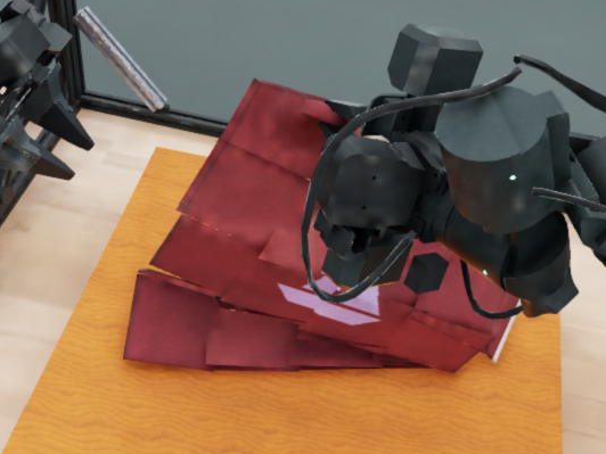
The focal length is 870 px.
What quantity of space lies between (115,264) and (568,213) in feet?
1.879

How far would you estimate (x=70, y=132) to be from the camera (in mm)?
783

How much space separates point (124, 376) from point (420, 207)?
1.373 ft

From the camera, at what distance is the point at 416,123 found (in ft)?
1.865

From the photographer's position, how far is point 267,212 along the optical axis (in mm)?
722

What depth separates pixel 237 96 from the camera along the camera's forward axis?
8.046 ft

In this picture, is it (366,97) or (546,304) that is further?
(366,97)

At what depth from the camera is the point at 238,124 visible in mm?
669

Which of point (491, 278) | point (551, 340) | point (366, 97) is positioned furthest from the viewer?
point (366, 97)

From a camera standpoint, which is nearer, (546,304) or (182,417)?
(546,304)

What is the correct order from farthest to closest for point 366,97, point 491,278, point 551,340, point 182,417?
point 366,97
point 551,340
point 182,417
point 491,278

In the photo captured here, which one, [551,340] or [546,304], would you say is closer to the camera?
[546,304]

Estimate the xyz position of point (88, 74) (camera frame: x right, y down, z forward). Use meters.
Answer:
(-0.606, -0.432, 2.464)

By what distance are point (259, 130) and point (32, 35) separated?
0.200m

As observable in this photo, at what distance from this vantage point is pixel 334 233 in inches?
21.07

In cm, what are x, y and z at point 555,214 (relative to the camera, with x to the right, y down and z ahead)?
(14.7, -0.7, 50.6)

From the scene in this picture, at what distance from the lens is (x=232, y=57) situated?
8.447 feet

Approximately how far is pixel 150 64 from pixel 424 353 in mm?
1855

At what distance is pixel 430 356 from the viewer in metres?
0.857

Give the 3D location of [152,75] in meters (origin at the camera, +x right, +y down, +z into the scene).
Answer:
(-0.430, -0.433, 2.484)

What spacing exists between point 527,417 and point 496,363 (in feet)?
0.208

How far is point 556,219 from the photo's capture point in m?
0.510

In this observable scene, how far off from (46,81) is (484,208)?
0.446m
